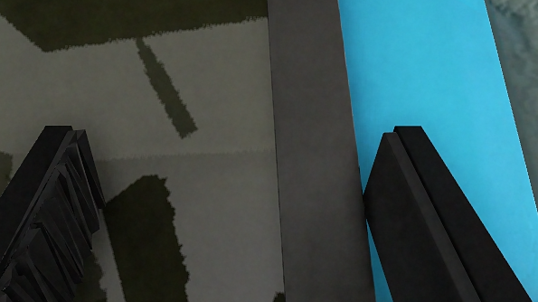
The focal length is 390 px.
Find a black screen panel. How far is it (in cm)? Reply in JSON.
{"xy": [330, 250], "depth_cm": 10.5}
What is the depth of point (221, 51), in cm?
13.1
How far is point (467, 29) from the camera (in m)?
0.14
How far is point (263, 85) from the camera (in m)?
0.12
